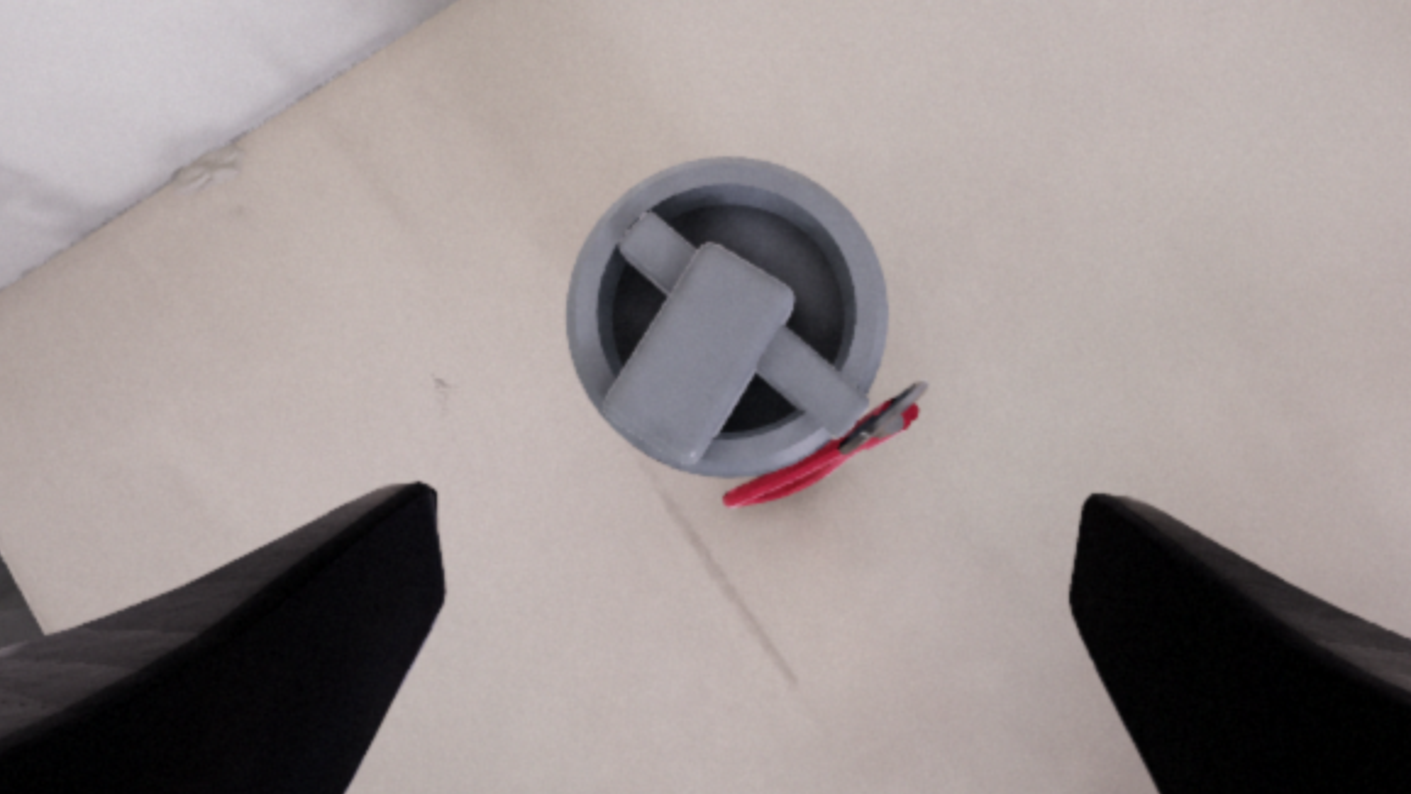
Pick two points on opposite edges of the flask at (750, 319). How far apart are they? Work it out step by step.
Actual span ≈ 7.6 cm
Endpoints: (590, 400), (878, 256)
Apparent span = √((878 - 590)² + (400 - 256)²) = 322 px
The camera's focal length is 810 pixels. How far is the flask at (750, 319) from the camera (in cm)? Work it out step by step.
Distance = focal length · actual span / apparent span = 810 · 7.6 / 322 = 19.1 cm
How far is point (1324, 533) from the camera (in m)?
0.324
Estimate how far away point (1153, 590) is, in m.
0.102
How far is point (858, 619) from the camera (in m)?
0.319
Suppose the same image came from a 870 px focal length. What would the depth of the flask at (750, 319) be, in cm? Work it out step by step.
Distance = focal length · actual span / apparent span = 870 · 7.6 / 322 = 20.5 cm
